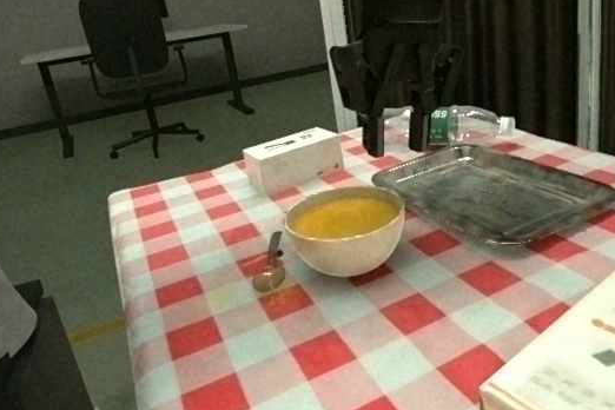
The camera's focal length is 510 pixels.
Confirm or deny: the white bowl at (357,258) is wider than 20 centimeters. No.
Pick the farther one: the small white box at (288,171) or the metal tray. My answer is the small white box.
From the camera, how far is the white bowl at (357,258) (cm)? Around 44.0 centimeters.
What's the depth of the spoon in this frame (cm)? Looks like 48.9 centimeters.
